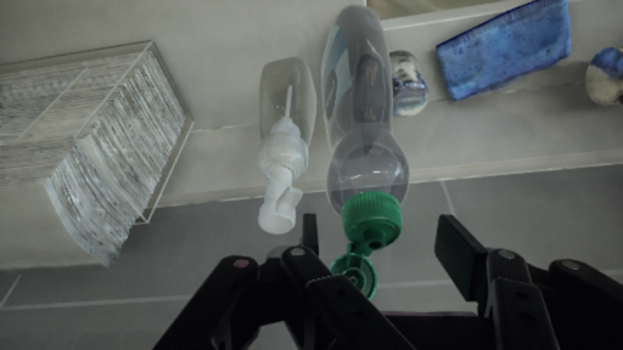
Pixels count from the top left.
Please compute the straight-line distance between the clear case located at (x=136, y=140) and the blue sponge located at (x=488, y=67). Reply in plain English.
~33.4 cm
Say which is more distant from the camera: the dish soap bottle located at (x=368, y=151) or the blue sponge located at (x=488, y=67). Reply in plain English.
That would be the blue sponge.
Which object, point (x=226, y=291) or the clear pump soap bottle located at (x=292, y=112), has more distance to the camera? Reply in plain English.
The clear pump soap bottle located at (x=292, y=112) is deeper.
